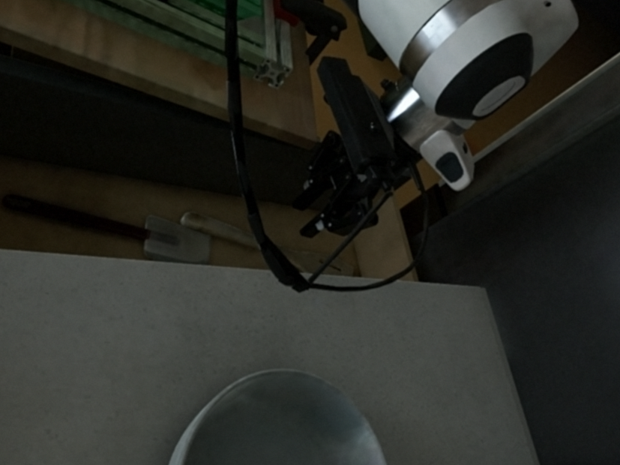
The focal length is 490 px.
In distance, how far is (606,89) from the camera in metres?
0.61

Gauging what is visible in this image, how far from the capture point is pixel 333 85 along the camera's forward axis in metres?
0.49

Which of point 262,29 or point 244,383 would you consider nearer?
point 244,383

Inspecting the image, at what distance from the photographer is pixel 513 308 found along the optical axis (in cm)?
65.0

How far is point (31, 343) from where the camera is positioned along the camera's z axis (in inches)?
13.61

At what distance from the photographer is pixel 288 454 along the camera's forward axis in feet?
1.33

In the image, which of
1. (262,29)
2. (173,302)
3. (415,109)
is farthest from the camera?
(262,29)

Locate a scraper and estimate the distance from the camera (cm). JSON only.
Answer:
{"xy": [181, 250], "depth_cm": 66.4}

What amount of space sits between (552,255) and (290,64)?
411 millimetres

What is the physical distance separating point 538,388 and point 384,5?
19.19 inches

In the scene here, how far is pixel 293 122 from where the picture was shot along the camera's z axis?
648 millimetres

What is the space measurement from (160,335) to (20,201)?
30.9cm

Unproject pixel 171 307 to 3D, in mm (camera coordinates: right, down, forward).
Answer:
(-120, 65, 418)

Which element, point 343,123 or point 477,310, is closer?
point 343,123

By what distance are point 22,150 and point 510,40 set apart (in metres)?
0.54

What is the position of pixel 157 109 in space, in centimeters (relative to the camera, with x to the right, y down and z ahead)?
(-17.7, -14.1, 58.2)

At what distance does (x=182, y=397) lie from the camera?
386 millimetres

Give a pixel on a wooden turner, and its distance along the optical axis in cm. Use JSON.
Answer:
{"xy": [220, 232], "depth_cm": 70.6}

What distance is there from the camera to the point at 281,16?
663 mm
